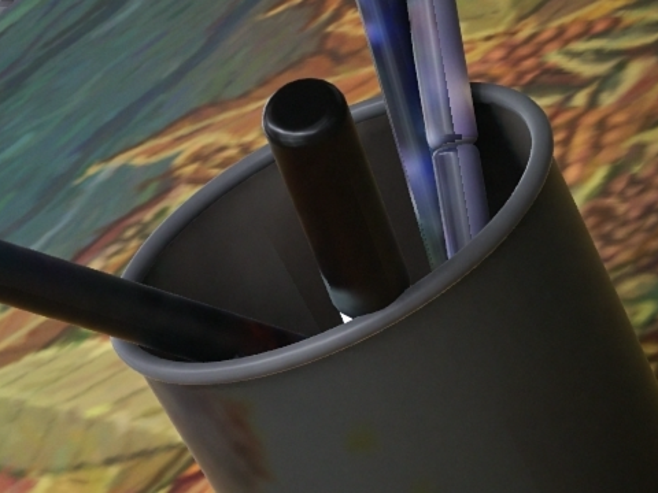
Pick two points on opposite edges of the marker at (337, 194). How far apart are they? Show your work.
Real size ≈ 1.3 cm
Opposite edges: (295, 210), (375, 181)
Size in pixels = √((375 - 295)² + (210 - 181)²) = 85 px
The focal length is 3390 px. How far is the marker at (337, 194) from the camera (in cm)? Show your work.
Depth = focal length × real size / size in pixels = 3390 × 1.3 / 85 = 51.8 cm
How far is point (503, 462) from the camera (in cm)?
56.4
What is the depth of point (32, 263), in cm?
54.7
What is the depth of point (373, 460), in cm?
56.0
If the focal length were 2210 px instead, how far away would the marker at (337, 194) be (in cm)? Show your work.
Depth = focal length × real size / size in pixels = 2210 × 1.3 / 85 = 33.8 cm
